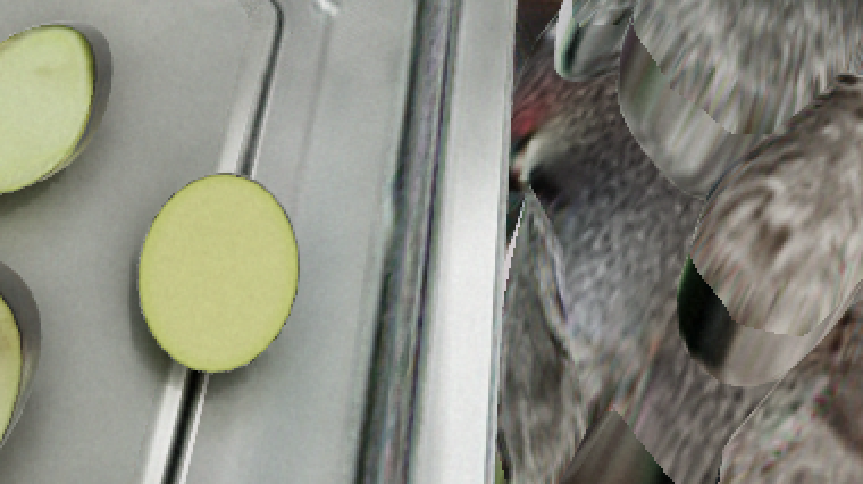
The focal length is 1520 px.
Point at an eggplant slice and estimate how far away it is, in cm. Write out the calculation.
Position in the image: (241, 271)
Endpoints: (138, 272), (299, 272)
Size in pixels = 299 − 138 = 161 px
Physical size ≈ 2.7 cm
Depth = focal length × physical size ÷ size in pixels = 1520 × 2.7 ÷ 161 = 25.5 cm
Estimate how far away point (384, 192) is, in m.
0.289
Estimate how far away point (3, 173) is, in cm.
27.4
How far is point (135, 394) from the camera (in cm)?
24.9
